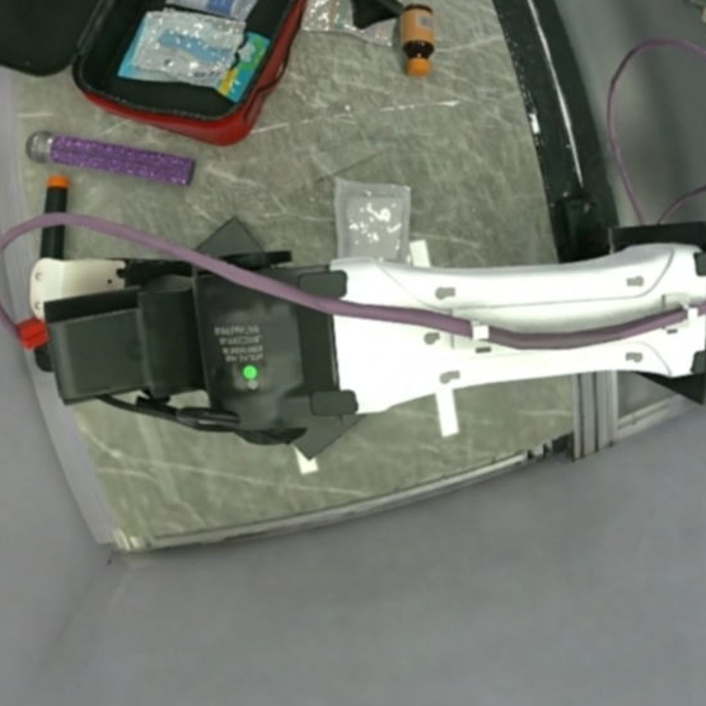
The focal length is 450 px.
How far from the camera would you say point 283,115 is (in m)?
0.505

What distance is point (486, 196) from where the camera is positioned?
561mm

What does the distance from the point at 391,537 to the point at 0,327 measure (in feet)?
1.947

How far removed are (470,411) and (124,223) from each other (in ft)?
1.706

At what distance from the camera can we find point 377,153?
0.531 m

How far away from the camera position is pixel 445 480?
0.642m

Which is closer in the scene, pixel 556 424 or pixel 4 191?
pixel 4 191

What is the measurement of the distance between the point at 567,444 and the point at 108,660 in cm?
70.7

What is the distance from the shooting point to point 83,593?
0.495 meters

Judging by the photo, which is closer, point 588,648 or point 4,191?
point 588,648

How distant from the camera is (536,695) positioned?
281mm

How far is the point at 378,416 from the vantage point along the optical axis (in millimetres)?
594

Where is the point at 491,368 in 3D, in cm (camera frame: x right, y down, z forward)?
(5.7, 0.7, 18.1)

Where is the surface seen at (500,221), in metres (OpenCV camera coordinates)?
(0.199, -0.174, 0.570)

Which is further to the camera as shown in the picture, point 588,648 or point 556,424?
point 556,424

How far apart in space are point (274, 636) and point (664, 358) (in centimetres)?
45.1

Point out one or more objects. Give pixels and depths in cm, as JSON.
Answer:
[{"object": "purple glitter microphone", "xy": [96, 152], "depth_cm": 44.4}, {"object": "brown medicine bottle", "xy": [422, 46], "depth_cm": 47.3}, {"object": "clear bag", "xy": [174, 41], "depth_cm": 41.5}]

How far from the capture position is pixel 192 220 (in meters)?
0.514
